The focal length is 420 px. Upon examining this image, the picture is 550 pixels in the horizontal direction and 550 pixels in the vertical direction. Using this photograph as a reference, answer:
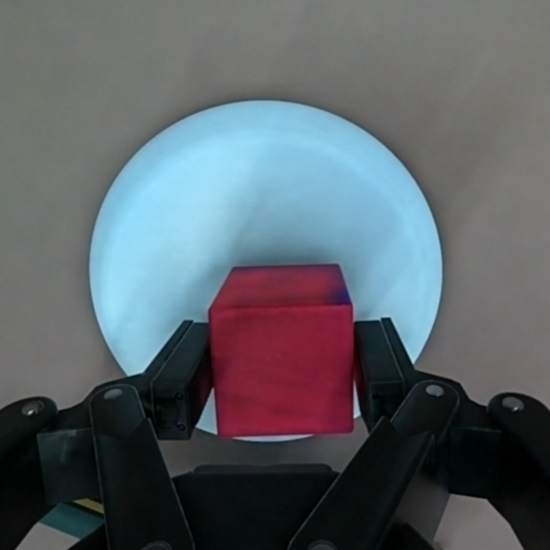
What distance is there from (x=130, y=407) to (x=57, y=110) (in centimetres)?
16.1

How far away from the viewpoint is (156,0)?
0.612 feet

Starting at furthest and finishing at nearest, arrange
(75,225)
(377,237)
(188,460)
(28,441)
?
(188,460) > (75,225) > (377,237) > (28,441)

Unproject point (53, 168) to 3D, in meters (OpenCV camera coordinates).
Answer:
(-0.109, -0.054, 0.214)

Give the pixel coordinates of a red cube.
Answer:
[272,374]

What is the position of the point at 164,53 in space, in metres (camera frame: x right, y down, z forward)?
(-0.052, -0.106, 0.193)

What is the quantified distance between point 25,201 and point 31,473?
0.152 metres

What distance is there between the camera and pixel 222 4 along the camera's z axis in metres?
0.185

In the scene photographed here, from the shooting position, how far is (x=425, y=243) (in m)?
0.194

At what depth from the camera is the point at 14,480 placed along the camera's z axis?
0.355 ft

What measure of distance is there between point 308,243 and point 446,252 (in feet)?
0.254

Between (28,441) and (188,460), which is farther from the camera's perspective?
(188,460)

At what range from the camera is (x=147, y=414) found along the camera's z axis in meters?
0.132

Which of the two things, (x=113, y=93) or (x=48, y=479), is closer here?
(x=48, y=479)

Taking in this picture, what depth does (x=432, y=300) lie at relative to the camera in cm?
20.5

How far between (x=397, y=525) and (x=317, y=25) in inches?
7.62

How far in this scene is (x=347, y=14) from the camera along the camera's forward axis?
0.597 ft

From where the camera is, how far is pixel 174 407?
13.9 centimetres
